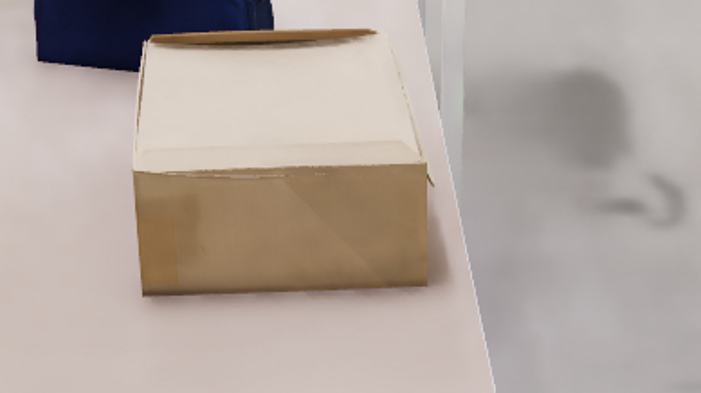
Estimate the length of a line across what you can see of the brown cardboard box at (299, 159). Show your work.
Actual span ≈ 18.3 cm
Endpoints: (131, 166), (426, 155)
Span in the image = √((426 - 131)² + (166 - 155)²) = 295 px
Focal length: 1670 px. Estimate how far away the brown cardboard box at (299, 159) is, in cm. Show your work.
Depth = focal length × actual span / span in the image = 1670 × 18.3 / 295 = 103.6 cm
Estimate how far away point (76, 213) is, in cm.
118.7
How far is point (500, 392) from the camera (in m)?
2.61
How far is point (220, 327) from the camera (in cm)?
103.2
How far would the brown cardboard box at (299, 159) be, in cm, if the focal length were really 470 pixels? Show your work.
Depth = focal length × actual span / span in the image = 470 × 18.3 / 295 = 29.2 cm
